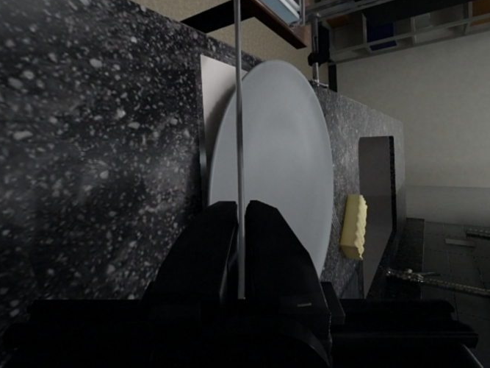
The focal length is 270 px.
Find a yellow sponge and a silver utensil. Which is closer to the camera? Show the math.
Yellow sponge: pixel (355, 230), depth ≈ 47.6 cm
Silver utensil: pixel (239, 146), depth ≈ 7.9 cm
Compare the depths: 7.9 < 47.6
Answer: silver utensil
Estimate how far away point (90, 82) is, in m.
0.132
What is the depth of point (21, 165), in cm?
10.9
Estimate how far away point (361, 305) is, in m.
0.063
